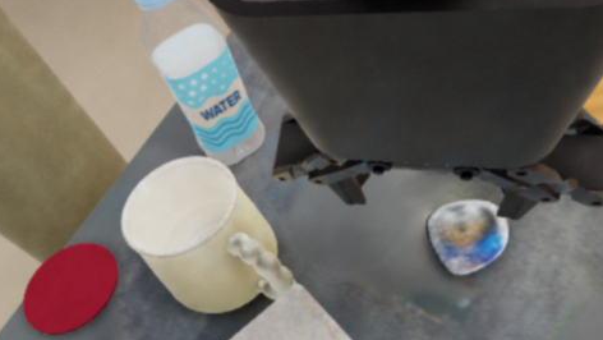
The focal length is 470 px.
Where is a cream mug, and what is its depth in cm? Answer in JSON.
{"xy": [224, 225], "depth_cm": 28.7}
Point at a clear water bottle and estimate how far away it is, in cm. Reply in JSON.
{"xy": [184, 31], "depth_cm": 32.5}
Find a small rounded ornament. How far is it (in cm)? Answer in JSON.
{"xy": [461, 223], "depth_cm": 34.3}
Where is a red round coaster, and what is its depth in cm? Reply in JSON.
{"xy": [90, 269], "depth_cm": 40.1}
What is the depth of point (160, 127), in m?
0.48
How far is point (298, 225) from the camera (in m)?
0.38
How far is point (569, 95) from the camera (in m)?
0.12
